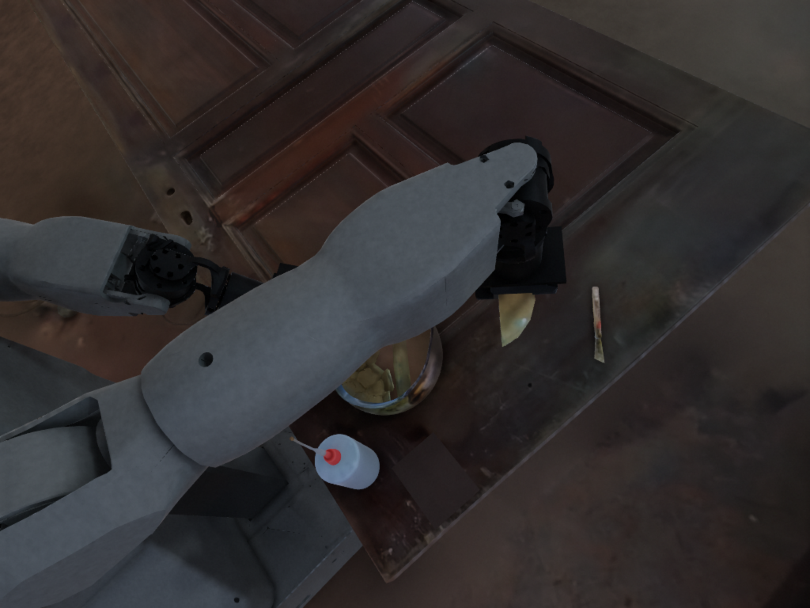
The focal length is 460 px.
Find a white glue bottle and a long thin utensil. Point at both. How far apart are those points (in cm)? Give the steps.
White glue bottle: pixel (362, 469), depth ≈ 52.7 cm
Long thin utensil: pixel (596, 314), depth ≈ 60.6 cm
Offset across the image ≈ 34.7 cm
Depth offset = 60.6 − 52.7 = 7.9 cm
Distance = √(offset across the image² + depth offset²) = √(34.7² + 7.9²) = 35.6 cm
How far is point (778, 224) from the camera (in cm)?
60.5
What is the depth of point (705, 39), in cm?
174.8
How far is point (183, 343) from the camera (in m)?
0.325
